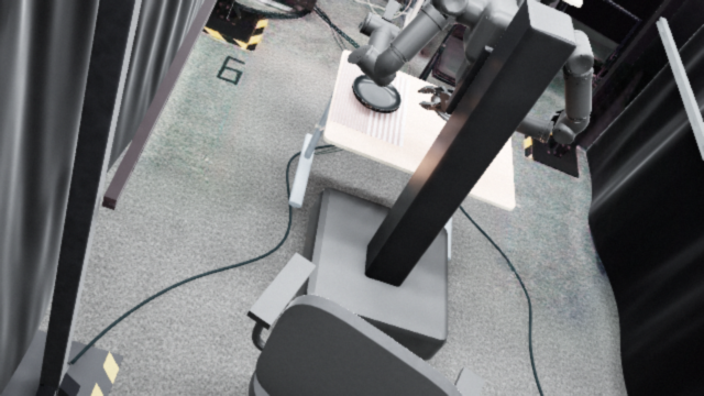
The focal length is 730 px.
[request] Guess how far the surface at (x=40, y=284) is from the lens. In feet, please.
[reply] 6.8
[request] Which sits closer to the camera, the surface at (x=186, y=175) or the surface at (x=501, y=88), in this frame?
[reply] surface at (x=501, y=88)
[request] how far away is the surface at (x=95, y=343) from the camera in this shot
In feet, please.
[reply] 8.1
